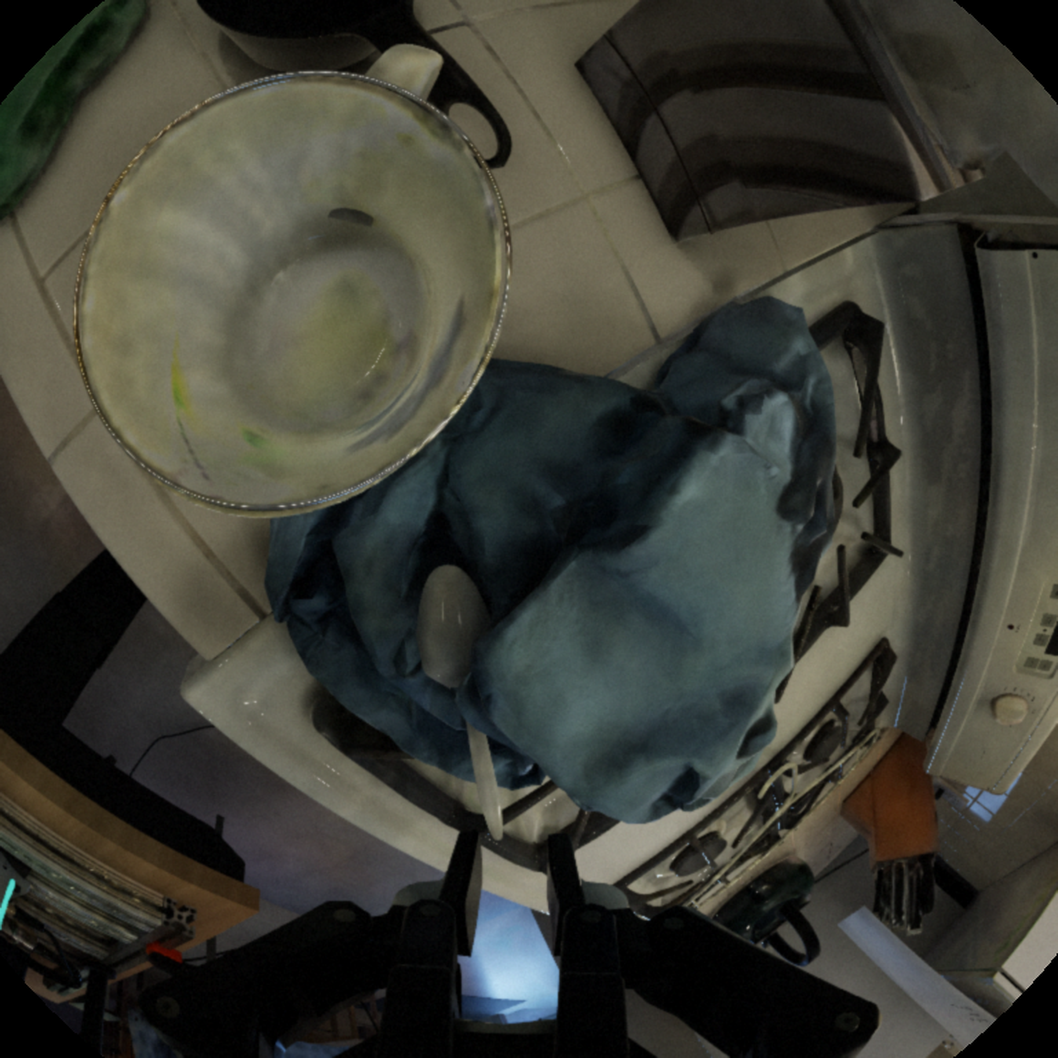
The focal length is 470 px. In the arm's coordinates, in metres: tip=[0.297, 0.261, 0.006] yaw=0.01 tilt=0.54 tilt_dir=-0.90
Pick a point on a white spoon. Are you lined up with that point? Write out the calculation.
White spoon: at (448, 604)
Going straight down, the gripper lands at: (460, 718)
Offset right in the picture ≈ 0.000 m
Offset up in the picture ≈ 0.060 m
Picture right, in the arm's axes = (cos(yaw), sin(yaw)) = (cos(0.01), sin(0.01)) = (1.000, 0.010)
Picture up, in the arm's axes = (-sin(yaw), cos(yaw)) = (-0.010, 1.000)
Move = offset right * picture right + offset up * picture up = 0.000 * (1.000, 0.010) + 0.060 * (-0.010, 1.000) = (-0.001, 0.060) m
Goal = tip + move = (0.297, 0.261) + (-0.001, 0.060) = (0.296, 0.321) m
Distance to move = sqrt((-0.001)^2 + 0.060^2) = 0.060 m
Lined up (within 0.02 m)? 0.060 >= 0.02, so no
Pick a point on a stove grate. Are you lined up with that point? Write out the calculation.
Stove grate: at (858, 339)
Going straight down, the gripper lands at: (460, 718)
Offset right in the picture ≈ 0.305 m
Offset up in the picture ≈ 0.180 m
Picture right, in the arm's axes = (cos(yaw), sin(yaw)) = (cos(0.01), sin(0.01)) = (1.000, 0.010)
Picture up, in the arm's axes = (-sin(yaw), cos(yaw)) = (-0.010, 1.000)
Move = offset right * picture right + offset up * picture up = 0.305 * (1.000, 0.010) + 0.180 * (-0.010, 1.000) = (0.303, 0.183) m
Goal = tip + move = (0.297, 0.261) + (0.303, 0.183) = (0.600, 0.444) m
Distance to move = sqrt(0.303^2 + 0.183^2) = 0.354 m
Lined up (within 0.02 m)? 0.354 >= 0.02, so no
